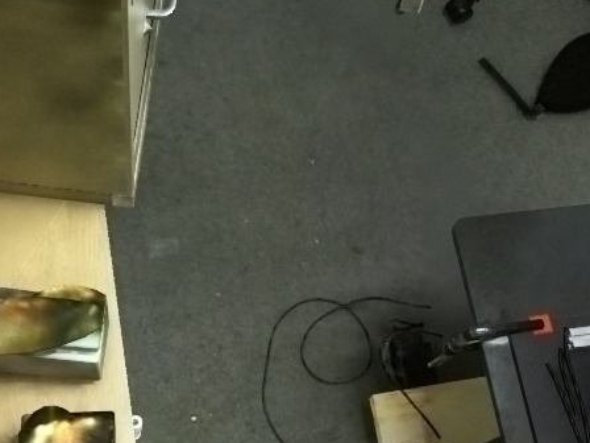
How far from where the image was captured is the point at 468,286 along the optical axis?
4.743ft

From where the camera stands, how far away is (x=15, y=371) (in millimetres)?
1140

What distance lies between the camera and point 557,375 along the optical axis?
140.6 cm

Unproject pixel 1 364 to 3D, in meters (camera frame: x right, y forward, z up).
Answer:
(-0.324, 1.112, -0.157)

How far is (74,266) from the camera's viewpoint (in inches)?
47.38

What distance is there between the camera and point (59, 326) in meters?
1.045

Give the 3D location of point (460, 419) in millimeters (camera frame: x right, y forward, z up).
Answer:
(318, 2002, -380)

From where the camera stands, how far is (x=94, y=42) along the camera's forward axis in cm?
86.4

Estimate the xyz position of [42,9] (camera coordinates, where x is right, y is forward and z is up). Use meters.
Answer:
(-0.212, 0.818, 0.177)

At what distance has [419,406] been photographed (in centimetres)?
199.9

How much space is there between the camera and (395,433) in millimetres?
1975

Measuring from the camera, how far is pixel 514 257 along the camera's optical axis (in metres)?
1.471
